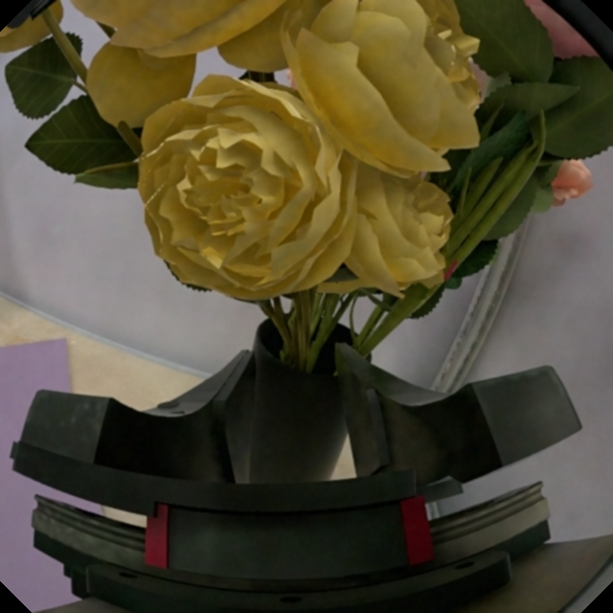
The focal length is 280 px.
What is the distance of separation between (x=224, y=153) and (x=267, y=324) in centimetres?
15.0

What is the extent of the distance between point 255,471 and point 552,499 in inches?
10.50

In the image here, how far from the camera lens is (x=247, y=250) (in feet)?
0.212

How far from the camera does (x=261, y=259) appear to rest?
0.211ft

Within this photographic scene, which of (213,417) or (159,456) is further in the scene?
(213,417)

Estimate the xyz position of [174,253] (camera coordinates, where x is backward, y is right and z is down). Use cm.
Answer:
(-5.5, -2.8, -1.1)

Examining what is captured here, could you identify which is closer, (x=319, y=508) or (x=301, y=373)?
(x=319, y=508)

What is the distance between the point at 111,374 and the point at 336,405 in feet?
1.256

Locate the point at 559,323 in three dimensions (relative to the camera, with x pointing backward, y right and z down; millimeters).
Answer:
(-207, 258, 17)

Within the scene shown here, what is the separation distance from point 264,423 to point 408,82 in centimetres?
16.8

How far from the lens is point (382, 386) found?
0.082 meters

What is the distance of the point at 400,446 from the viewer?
0.207ft

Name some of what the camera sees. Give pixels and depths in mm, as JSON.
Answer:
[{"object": "yellow flowers", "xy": [270, 176], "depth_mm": 46}]

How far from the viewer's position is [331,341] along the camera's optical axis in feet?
0.683

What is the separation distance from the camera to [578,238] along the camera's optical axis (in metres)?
0.188

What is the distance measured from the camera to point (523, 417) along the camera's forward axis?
29 millimetres

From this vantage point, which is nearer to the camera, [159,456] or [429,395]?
[159,456]

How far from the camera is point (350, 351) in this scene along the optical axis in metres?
0.124
